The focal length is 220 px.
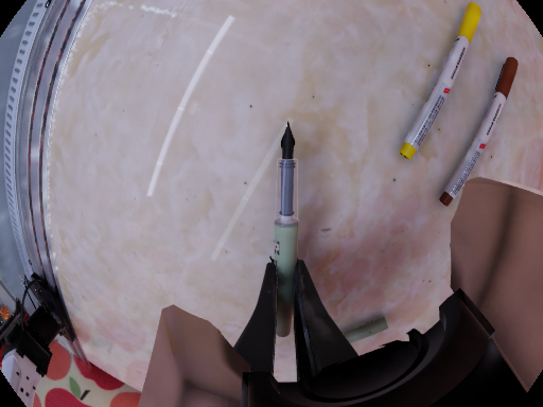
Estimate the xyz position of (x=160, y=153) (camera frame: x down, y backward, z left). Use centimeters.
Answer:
(-3.2, -12.3, 6.9)

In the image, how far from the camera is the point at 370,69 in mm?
99

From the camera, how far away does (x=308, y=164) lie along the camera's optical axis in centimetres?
12.2

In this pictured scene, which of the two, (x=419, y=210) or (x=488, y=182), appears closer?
(x=488, y=182)

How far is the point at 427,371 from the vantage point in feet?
0.044

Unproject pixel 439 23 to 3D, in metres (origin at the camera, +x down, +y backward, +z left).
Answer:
(-0.119, -0.078, -0.111)

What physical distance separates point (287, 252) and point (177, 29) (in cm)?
14.2

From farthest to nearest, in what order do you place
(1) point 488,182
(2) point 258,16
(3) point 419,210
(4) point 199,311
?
(4) point 199,311 > (3) point 419,210 > (2) point 258,16 > (1) point 488,182

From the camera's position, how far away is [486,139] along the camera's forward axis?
0.094 metres

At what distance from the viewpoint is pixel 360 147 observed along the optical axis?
117mm

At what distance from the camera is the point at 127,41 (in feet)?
0.308

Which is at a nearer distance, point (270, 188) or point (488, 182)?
point (488, 182)

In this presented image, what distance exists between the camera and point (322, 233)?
13.9 cm

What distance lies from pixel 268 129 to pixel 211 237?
0.080m

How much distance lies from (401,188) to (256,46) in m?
0.122

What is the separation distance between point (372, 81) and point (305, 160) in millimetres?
62

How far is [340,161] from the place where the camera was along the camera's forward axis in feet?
0.395

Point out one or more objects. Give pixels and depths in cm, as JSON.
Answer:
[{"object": "light green pen cap", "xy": [379, 322], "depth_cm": 16.3}, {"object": "white pen", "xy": [413, 141], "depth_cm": 10.3}]
